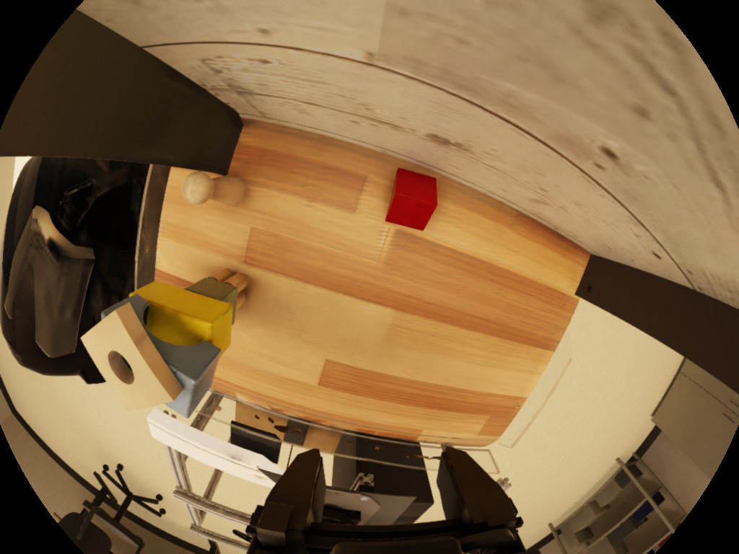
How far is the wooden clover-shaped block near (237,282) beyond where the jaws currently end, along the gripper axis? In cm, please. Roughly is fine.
Approximately 8 centimeters.

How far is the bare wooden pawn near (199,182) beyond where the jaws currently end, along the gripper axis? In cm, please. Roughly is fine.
Approximately 3 centimeters.

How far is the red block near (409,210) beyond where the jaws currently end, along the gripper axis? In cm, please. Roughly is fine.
Approximately 9 centimeters.

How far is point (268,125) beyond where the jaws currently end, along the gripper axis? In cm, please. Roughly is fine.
Approximately 8 centimeters.

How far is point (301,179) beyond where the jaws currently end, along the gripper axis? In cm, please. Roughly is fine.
Approximately 9 centimeters.

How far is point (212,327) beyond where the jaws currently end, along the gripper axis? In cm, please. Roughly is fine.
Approximately 2 centimeters.

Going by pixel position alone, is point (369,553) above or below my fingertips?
Below.

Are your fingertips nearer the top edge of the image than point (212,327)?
No.

